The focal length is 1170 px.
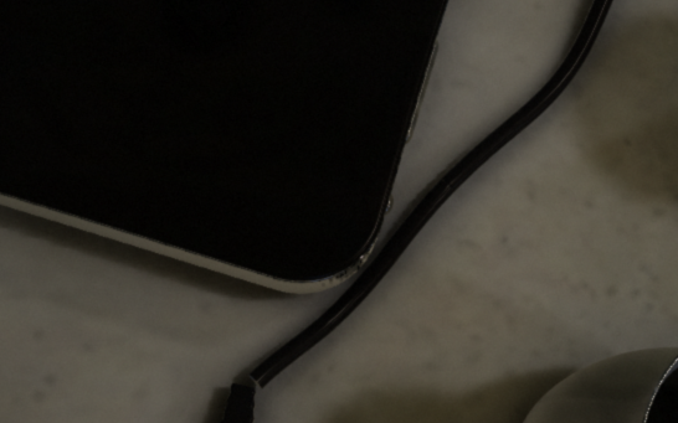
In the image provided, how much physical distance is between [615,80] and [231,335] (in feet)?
0.595

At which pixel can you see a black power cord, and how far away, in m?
(574, 53), 0.460 m

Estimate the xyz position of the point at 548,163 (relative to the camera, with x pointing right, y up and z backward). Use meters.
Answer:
(0.081, 0.019, -0.457)

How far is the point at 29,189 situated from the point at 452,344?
0.164m

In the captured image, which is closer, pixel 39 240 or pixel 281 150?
pixel 281 150

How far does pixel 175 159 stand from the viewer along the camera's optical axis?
0.412 meters

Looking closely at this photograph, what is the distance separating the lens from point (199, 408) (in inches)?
16.97

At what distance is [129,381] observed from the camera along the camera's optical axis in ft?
1.419

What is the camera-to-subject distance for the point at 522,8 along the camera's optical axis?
18.56 inches

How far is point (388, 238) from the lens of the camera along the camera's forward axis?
0.448 metres

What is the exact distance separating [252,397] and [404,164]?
10.8 cm

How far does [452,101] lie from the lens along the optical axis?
1.514 ft

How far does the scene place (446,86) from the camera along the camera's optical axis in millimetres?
463

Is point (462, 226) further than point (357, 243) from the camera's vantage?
Yes

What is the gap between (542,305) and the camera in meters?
0.445

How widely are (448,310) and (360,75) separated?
0.095 metres

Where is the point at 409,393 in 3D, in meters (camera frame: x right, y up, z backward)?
(0.026, -0.068, -0.435)
